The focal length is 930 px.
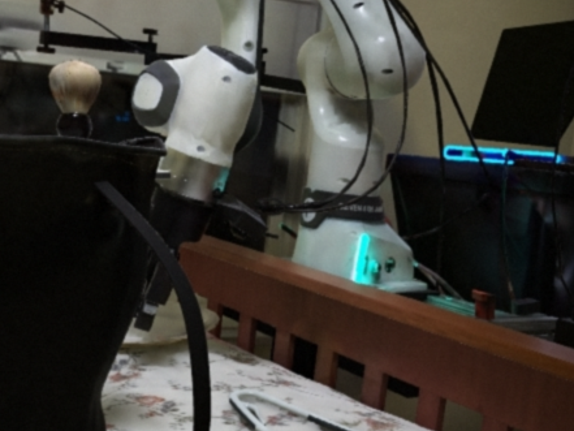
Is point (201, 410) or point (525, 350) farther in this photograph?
point (525, 350)

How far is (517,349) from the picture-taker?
967mm

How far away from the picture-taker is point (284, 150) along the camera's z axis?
2.39m

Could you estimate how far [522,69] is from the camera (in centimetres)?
165.2

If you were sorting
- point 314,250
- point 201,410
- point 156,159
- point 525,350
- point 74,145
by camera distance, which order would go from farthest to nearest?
point 314,250
point 525,350
point 156,159
point 74,145
point 201,410

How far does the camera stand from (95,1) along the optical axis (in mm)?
2063

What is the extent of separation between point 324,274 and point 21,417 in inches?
27.85

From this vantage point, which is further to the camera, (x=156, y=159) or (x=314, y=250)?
(x=314, y=250)

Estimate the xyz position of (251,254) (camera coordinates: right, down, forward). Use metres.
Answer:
(-0.054, 0.060, 1.421)

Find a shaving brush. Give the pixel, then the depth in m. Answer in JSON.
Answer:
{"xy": [80, 93], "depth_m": 0.944}

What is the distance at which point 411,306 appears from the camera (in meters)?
1.13

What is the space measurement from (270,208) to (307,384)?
0.23 metres

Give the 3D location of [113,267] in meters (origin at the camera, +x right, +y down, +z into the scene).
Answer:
(-0.127, 0.038, 0.672)

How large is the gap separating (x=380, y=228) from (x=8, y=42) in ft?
3.31

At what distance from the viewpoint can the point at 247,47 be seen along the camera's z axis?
1252 millimetres

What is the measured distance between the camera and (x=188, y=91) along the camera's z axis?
112.1cm

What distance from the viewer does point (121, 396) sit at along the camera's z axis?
102.4 cm

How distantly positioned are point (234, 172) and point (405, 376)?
4.182 feet
